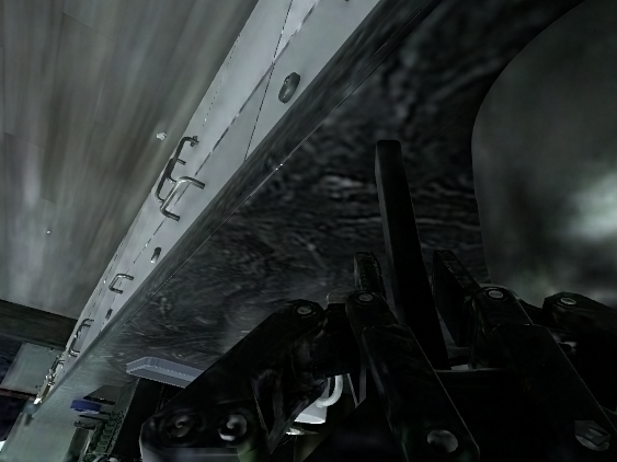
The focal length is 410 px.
How far is pixel (463, 187) from the base door at (260, 60)? Answer: around 374 millimetres
Which is the far one, pixel (535, 117) or the plastic lid at (170, 374)? Answer: the plastic lid at (170, 374)
please estimate depth for the base door at (260, 60) Answer: around 529 millimetres
